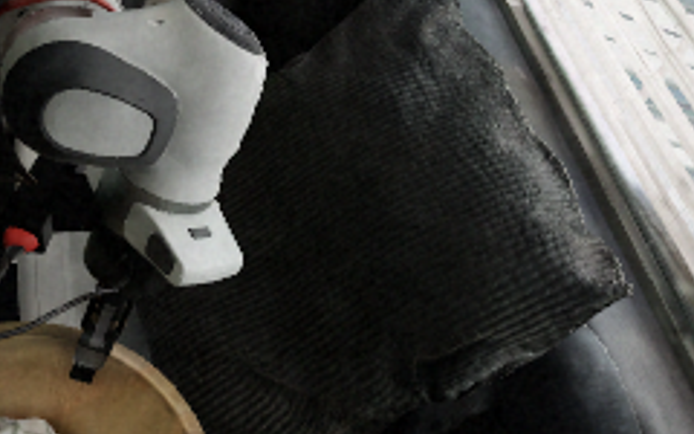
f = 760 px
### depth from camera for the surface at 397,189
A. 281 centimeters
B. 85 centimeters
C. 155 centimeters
B

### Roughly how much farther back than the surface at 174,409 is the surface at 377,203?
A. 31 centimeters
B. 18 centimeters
B

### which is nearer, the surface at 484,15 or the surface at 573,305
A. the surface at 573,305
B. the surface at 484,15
A

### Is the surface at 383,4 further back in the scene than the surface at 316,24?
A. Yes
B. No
B

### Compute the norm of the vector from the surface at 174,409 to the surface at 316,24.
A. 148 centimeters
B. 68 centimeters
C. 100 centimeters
C

